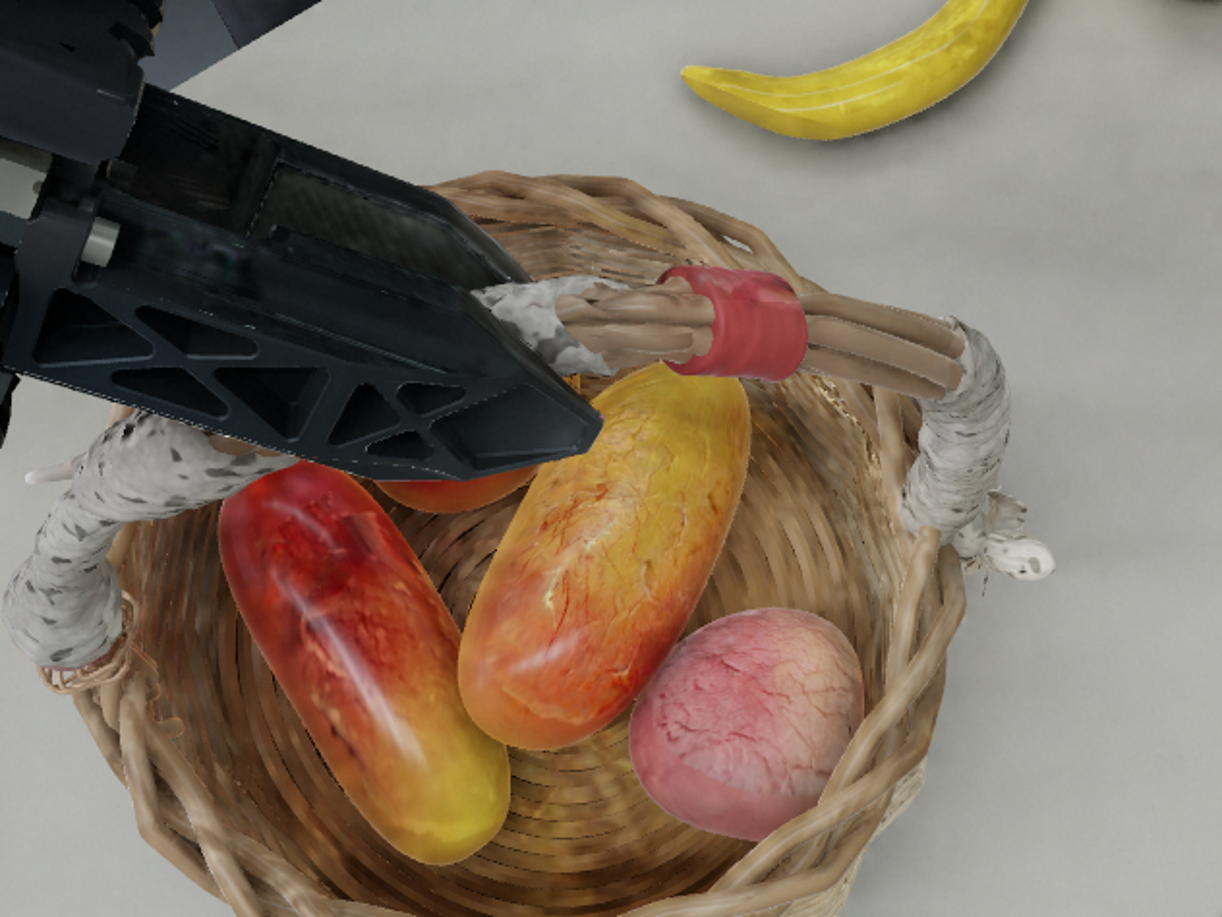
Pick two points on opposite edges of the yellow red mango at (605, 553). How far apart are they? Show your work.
Actual size ≈ 5.1 cm
Opposite edges: (518, 509), (697, 599)
Size in the image = sqrt((697 - 518)^2 + (599 - 509)^2) = 200 px
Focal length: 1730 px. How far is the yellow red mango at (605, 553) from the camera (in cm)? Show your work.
Distance from the camera = focal length * actual size / size in the image = 1730 * 5.1 / 200 = 44.1 cm
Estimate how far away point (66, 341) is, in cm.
20.9
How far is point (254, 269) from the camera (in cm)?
21.1
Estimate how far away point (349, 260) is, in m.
0.217
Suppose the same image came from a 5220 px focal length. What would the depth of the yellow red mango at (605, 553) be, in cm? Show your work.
Distance from the camera = focal length * actual size / size in the image = 5220 * 5.1 / 200 = 133.1 cm
